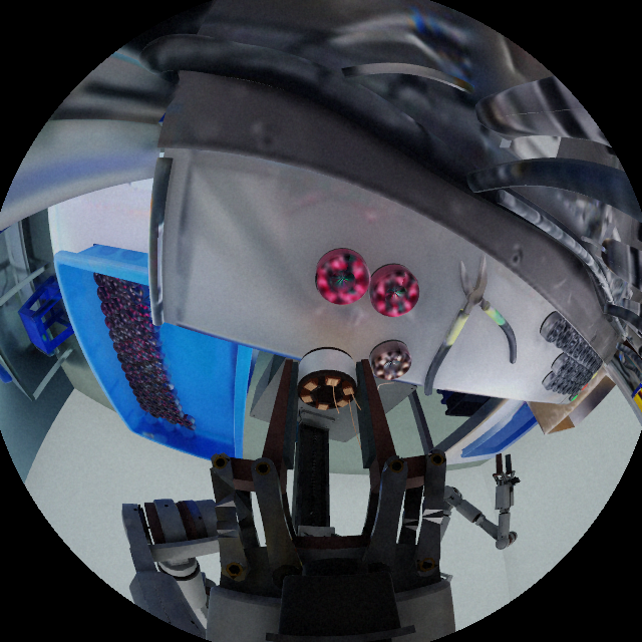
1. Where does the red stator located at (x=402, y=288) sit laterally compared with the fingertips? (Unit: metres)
Probably 0.052m right.
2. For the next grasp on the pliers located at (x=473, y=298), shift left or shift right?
Going by the photo, right.
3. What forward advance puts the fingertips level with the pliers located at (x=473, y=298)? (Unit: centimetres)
Something like 4.3cm.
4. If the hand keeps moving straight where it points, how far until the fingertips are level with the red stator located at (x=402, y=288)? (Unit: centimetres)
4.0cm forward.
